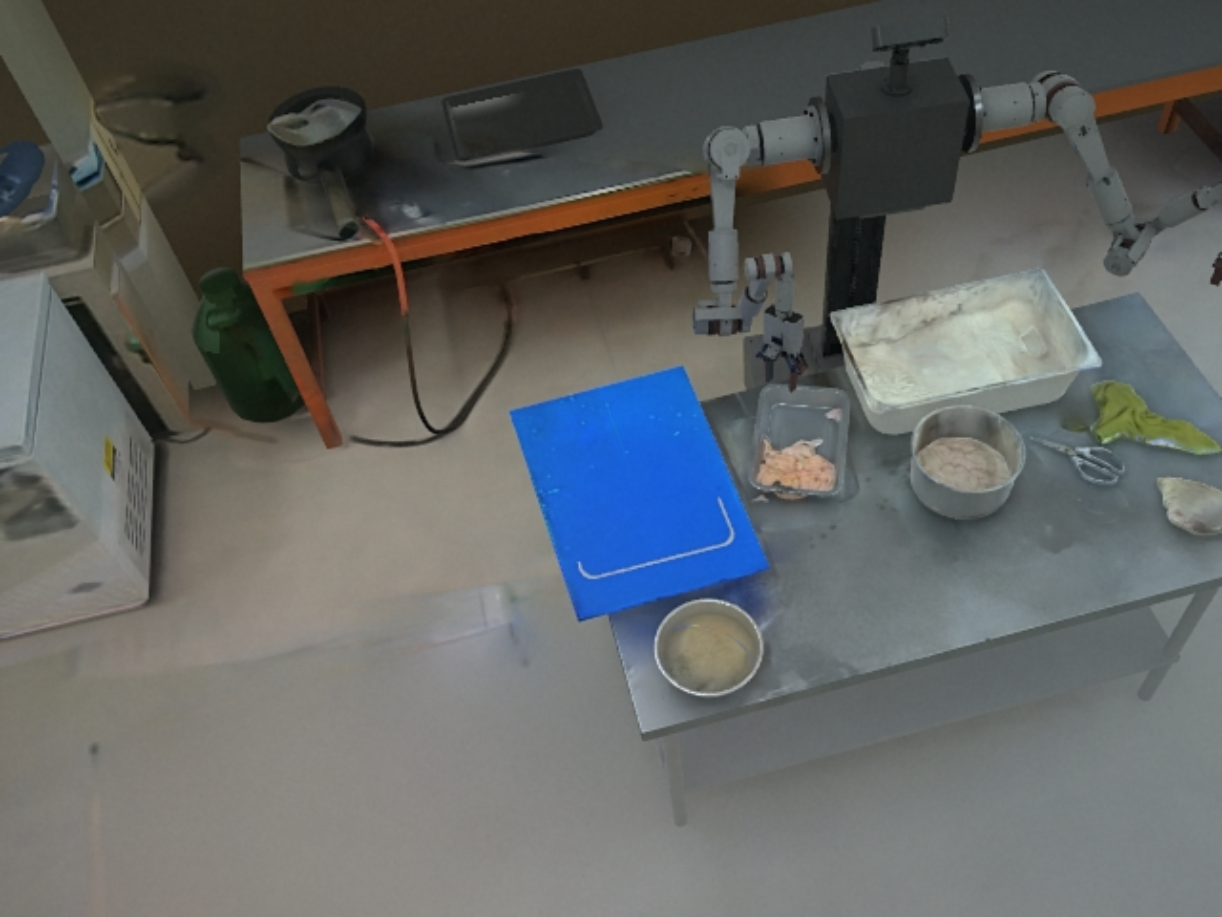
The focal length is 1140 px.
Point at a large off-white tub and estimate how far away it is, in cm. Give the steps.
Pixel: (1041, 386)
Edge pixels: (849, 376), (1080, 327)
Size in pixels = sqrt((1080 - 849)**2 + (376 - 327)**2) = 236 px
Real size ~ 54.5 cm
Distance = focal length * real size / size in pixels = 1140 * 54.5 / 236 = 263.3 cm
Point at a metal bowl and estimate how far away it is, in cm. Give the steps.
Pixel: (703, 656)
Edge pixels: (672, 611), (744, 683)
Size in pixels = sqrt((744 - 672)**2 + (683 - 611)**2) = 102 px
Real size ~ 20.6 cm
Distance = focal length * real size / size in pixels = 1140 * 20.6 / 102 = 230.2 cm
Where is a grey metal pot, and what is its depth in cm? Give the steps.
Pixel: (927, 432)
Edge pixels: (911, 462), (1025, 462)
Size in pixels = 1025 - 911 = 114 px
Real size ~ 23.7 cm
Distance = focal length * real size / size in pixels = 1140 * 23.7 / 114 = 237.0 cm
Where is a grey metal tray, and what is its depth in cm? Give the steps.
Pixel: (787, 425)
Edge pixels: (754, 435), (847, 445)
Size in pixels = sqrt((847 - 754)**2 + (445 - 435)**2) = 94 px
Real size ~ 21.1 cm
Distance = focal length * real size / size in pixels = 1140 * 21.1 / 94 = 255.9 cm
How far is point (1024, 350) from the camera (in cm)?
271.6
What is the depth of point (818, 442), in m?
2.662
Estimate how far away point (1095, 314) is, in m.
2.831
